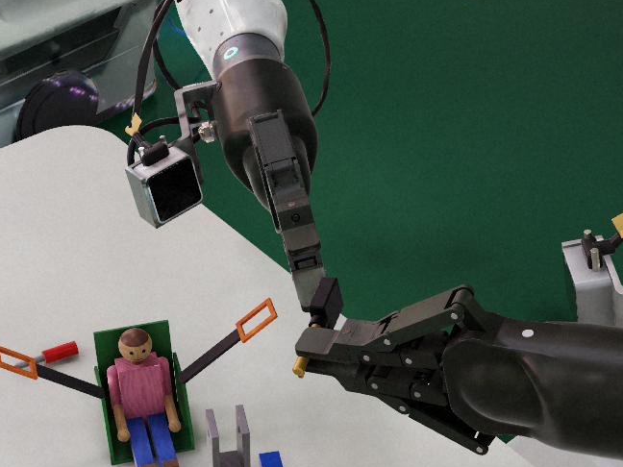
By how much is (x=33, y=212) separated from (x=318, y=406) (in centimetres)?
39.2

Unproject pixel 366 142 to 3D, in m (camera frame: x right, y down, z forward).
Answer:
(0.113, -0.187, 2.810)

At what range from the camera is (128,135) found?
110.99 inches

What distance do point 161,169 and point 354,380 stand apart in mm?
255

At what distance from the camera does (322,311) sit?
0.842 m

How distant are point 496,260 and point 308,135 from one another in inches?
60.78

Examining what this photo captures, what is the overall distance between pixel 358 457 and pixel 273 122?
31.6cm

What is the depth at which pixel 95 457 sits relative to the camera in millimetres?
1101

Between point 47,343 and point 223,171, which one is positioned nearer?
point 47,343

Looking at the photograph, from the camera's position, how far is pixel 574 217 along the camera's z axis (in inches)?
103.03

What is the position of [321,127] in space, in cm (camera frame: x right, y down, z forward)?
(2.1, -22.2, 285.4)

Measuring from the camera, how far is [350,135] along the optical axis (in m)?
2.829

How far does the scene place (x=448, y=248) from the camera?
2.536m

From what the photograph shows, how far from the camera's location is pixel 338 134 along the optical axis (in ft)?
9.299

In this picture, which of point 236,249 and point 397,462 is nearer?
point 397,462

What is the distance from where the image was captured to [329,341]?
818 mm

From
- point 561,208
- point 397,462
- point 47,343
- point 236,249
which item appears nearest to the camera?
point 397,462
